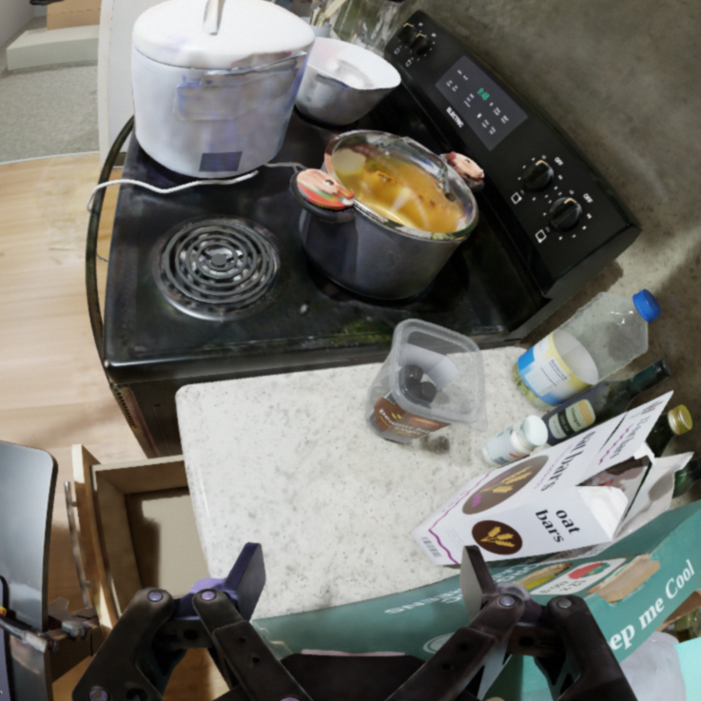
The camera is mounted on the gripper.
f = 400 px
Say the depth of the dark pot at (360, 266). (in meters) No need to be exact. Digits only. 0.48
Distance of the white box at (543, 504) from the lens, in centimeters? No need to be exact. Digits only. 26
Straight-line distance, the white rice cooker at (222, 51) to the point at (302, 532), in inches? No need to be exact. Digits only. 22
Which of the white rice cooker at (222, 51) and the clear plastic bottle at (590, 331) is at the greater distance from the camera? clear plastic bottle
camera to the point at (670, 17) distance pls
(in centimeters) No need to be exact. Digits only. 31
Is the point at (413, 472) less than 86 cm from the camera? yes
